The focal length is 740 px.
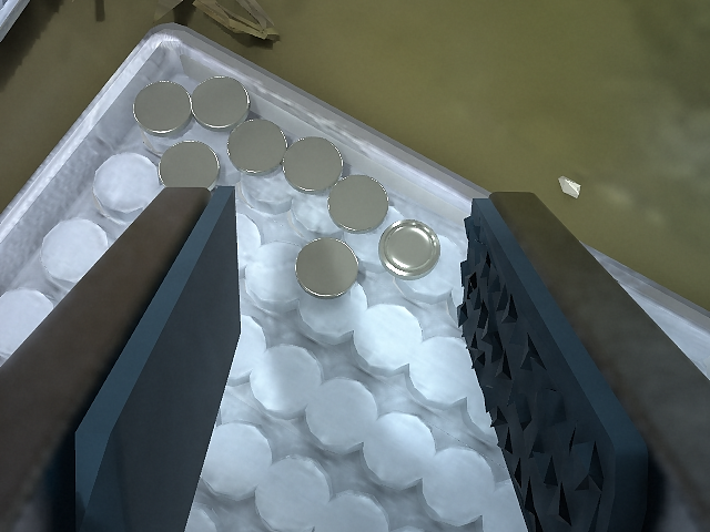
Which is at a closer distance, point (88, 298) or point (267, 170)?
point (88, 298)

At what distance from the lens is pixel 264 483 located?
0.410 ft

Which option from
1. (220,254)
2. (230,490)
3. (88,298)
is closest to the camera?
(88,298)

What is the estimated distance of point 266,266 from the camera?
5.37 inches

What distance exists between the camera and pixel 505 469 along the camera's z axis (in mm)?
130

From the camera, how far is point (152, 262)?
6.7 centimetres

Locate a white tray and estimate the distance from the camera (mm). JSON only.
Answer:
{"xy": [406, 185], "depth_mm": 142}

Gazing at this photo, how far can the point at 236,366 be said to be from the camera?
0.13m

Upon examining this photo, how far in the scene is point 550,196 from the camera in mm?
154

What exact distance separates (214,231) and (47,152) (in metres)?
0.10

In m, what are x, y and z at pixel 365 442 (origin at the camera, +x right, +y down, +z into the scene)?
(0.002, 0.031, 0.127)

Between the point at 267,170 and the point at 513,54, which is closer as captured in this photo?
the point at 267,170

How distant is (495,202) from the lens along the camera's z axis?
3.48 inches

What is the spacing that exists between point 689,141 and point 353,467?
98mm

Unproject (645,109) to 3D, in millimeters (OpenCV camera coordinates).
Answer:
(62, -34, 159)

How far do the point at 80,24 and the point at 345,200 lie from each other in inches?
2.98

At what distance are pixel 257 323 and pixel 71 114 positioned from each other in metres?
0.06

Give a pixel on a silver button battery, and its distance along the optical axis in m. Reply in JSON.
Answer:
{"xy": [332, 273], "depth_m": 0.133}

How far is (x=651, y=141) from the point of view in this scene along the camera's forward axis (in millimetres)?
157
